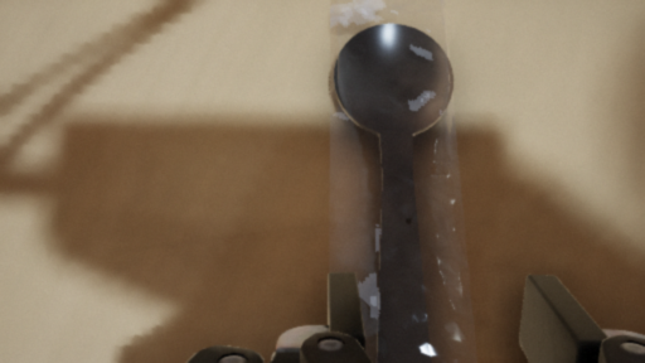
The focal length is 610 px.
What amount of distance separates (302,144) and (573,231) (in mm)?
90

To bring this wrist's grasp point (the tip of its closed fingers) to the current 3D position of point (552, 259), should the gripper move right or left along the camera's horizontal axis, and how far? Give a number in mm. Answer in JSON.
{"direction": "right", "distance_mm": 39}

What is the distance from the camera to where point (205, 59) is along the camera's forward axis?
22.0cm

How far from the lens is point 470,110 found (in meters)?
0.211

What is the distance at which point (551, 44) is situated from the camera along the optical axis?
0.730ft

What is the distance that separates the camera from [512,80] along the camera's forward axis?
21.6 cm

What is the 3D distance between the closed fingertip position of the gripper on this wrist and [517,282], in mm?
32

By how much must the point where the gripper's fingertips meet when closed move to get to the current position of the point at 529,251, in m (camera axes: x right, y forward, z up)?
(0.032, 0.022, 0.012)

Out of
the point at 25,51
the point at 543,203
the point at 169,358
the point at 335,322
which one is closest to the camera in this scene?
the point at 335,322

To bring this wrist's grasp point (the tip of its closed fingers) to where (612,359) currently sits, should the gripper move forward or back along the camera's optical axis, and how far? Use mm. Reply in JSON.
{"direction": "back", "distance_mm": 53}

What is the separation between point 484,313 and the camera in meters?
0.181

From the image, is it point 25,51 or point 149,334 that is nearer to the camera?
point 149,334

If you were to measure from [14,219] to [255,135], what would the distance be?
80 millimetres

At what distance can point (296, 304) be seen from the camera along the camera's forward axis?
18.2cm

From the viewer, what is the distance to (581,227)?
192mm

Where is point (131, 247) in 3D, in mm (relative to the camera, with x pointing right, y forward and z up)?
(-59, 190, -20)

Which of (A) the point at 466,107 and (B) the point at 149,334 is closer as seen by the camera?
(B) the point at 149,334

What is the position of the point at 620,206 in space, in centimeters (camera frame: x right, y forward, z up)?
(9.5, 19.5, -0.8)

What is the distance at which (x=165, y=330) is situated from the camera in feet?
0.586

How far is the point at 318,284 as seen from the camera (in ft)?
0.605

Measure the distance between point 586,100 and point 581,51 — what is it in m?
0.021

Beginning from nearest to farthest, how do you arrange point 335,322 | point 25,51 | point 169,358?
point 335,322
point 169,358
point 25,51

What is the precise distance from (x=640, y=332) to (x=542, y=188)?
5.1 centimetres

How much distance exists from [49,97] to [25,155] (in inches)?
0.90

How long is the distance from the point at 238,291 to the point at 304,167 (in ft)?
0.150

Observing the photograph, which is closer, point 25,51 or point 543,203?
point 543,203

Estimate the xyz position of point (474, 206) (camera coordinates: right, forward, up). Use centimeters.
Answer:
(4.8, 19.5, -0.8)
